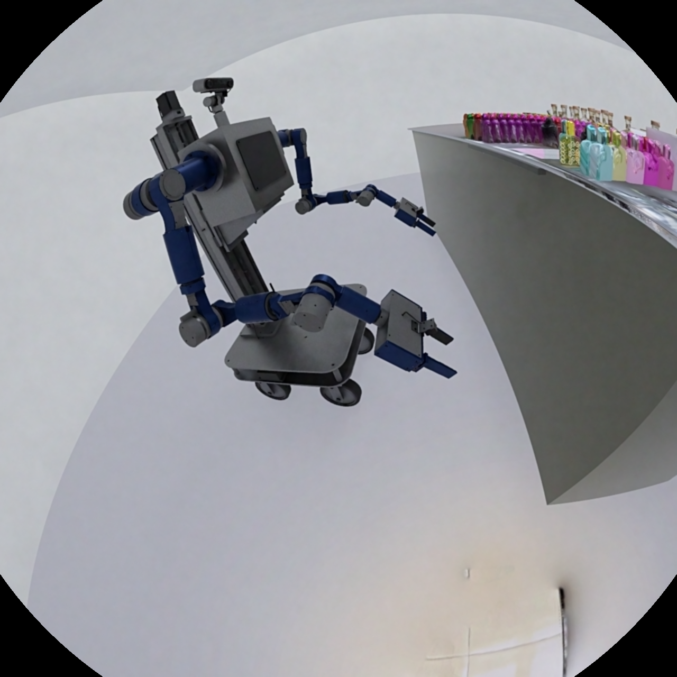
Q: what depth is pixel <284, 366> at
A: approx. 1010 mm
Q: what depth is pixel <261, 302> at
A: approx. 527 mm
Q: what depth is the yellow bottle seen at <616, 176> at
A: approx. 316 mm
Q: what depth is pixel <342, 202> at
A: approx. 1111 mm
Q: what depth is pixel <295, 346> at
A: approx. 1075 mm
Q: what depth is pixel <281, 329> at
A: approx. 1184 mm
Q: What's the depth of pixel <251, 139> in this frame?
A: approx. 645 mm
Q: Estimate the distance between the camera and pixel <346, 346>.
A: approx. 1001 mm
